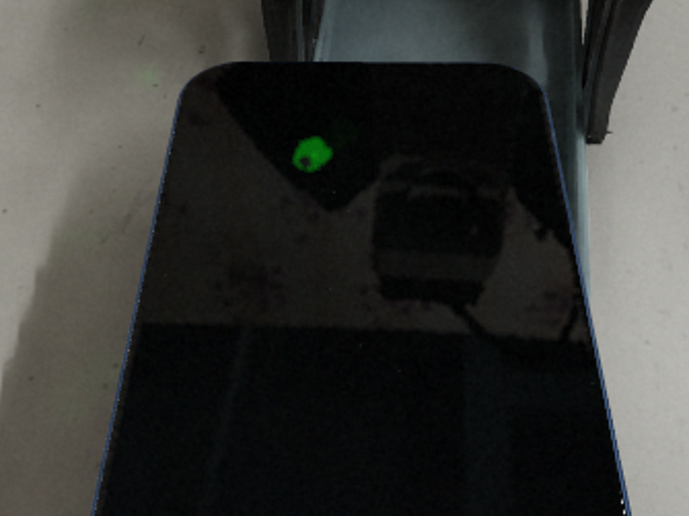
Q: Which is the far one, the spot at pixel (40, 105) or the spot at pixel (188, 385)? Use a full sentence.
A: Of the spot at pixel (40, 105) and the spot at pixel (188, 385), the one with the larger depth is the spot at pixel (40, 105).
Q: Which is the far one, the spot at pixel (663, 40) or the spot at pixel (75, 243)? Use a full sentence.
A: Of the spot at pixel (663, 40) and the spot at pixel (75, 243), the one with the larger depth is the spot at pixel (663, 40).
Q: Which is the far one, the spot at pixel (297, 214) or the spot at pixel (675, 381)? Use a full sentence.
A: Of the spot at pixel (297, 214) and the spot at pixel (675, 381), the one with the larger depth is the spot at pixel (675, 381).
Q: Could you estimate how far the spot at pixel (484, 112) is from the camera? Use a full sentence.
A: The spot at pixel (484, 112) lies at roughly 16.0 centimetres from the camera.
